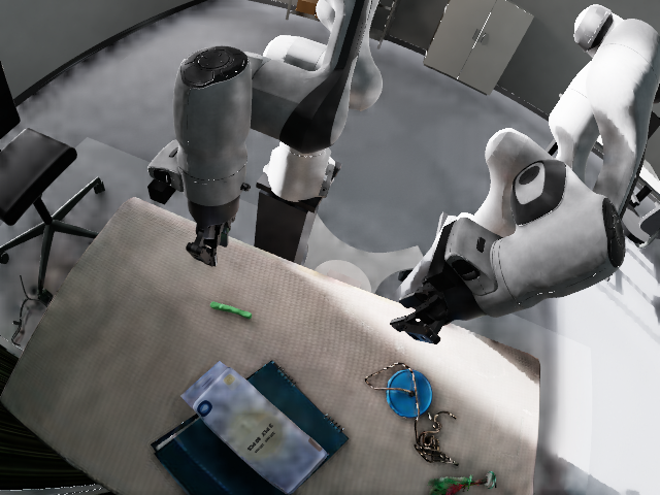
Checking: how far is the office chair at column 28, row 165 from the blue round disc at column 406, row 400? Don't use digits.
One hundred sixty centimetres.
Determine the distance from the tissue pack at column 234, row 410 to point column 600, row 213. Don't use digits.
Fifty-two centimetres.
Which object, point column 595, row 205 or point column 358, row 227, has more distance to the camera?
Point column 358, row 227.
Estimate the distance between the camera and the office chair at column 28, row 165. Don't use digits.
One hundred centimetres.
